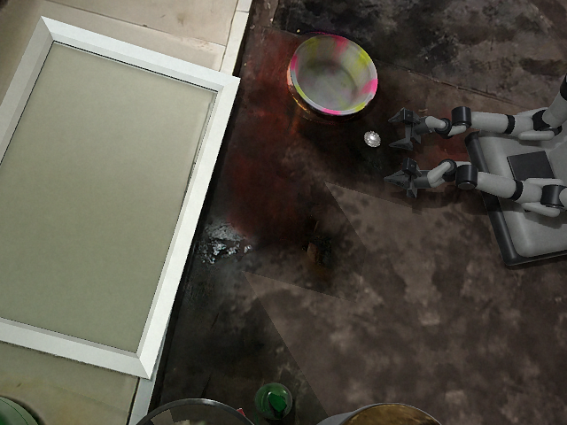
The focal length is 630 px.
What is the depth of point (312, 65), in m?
2.31
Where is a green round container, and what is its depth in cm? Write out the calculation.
Location: (270, 400)
Edge pixels: (273, 382), (273, 419)
Apparent size = 419 - 382 = 37 px
Real size ~ 10.1 cm
Distance = focal length * real size / apparent size = 630 * 10.1 / 37 = 172.0 cm
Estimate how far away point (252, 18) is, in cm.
233.7
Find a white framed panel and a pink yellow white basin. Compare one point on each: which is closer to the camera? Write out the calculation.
White framed panel: at (41, 252), depth ~ 182.2 cm
Pink yellow white basin: at (326, 75), depth ~ 231.0 cm
Compare the depths: 182.2 < 231.0
Answer: white framed panel
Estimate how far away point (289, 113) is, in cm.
224.7
